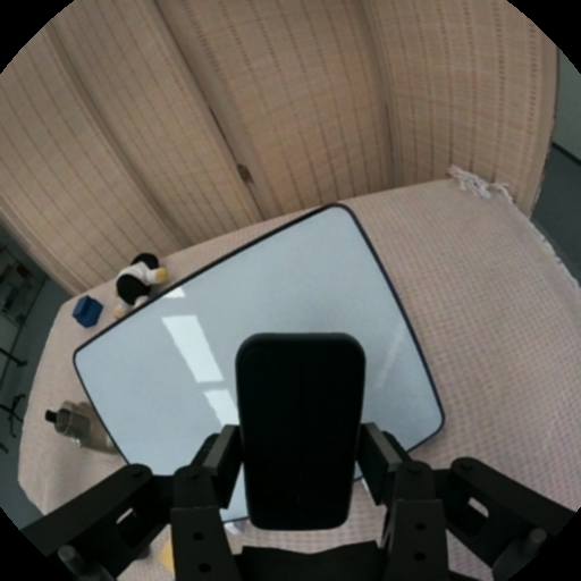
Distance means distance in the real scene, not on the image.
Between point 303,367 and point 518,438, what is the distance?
0.920 ft

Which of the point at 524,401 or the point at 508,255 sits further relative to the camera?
the point at 508,255

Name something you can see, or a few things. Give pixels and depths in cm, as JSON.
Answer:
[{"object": "blue toy block", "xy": [85, 316], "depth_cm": 48.0}, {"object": "black box", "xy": [295, 482], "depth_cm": 8.6}]

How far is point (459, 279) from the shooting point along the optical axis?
0.294 m

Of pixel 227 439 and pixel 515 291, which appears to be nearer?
pixel 227 439

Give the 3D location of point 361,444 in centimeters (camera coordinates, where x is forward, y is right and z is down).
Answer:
(9.5, 3.2, 6.9)

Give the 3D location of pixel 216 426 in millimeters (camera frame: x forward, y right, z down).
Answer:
(174, -60, 109)

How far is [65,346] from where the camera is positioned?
0.511 meters

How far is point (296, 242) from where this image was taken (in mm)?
182

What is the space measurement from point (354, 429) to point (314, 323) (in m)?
0.097

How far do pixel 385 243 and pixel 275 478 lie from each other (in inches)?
14.35

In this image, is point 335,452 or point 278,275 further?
point 278,275

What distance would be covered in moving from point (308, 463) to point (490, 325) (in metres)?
0.291

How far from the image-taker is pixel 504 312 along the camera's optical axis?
9.52 inches

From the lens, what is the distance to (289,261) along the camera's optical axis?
0.181 metres

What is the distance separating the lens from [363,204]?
0.450 metres

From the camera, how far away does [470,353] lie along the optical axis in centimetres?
23.4

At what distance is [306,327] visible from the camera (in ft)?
0.586
